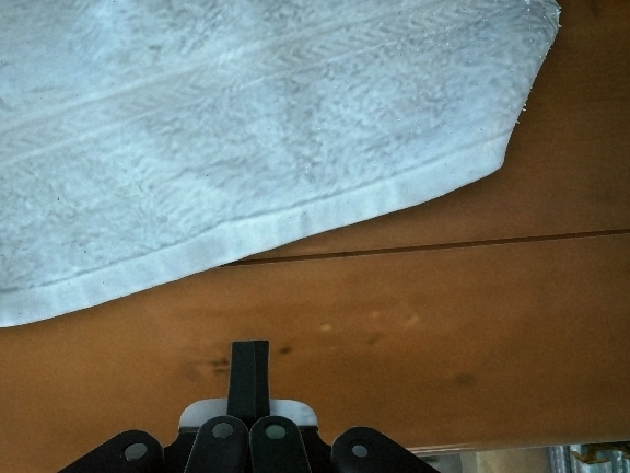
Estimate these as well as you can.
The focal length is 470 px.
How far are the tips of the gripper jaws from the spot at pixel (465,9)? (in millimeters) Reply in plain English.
From the fingertips, the distance to the spot at pixel (465,9) comes to 152 mm.
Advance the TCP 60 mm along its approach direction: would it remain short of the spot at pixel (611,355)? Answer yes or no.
no
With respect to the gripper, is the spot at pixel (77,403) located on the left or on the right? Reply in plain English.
Measured against the claw, the spot at pixel (77,403) lies left.
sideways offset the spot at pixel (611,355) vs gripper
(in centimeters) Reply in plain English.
Laterally, the spot at pixel (611,355) lies away from the gripper tips by 14.2 cm right.
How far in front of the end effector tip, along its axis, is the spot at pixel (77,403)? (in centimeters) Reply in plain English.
Measured along the approach axis, the fingertips are short of the spot at pixel (77,403) by 2.5 cm.
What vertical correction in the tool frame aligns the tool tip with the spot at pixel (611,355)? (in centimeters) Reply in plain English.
The gripper's vertical error to the spot at pixel (611,355), expressed in its own frame, is 1.4 cm down.
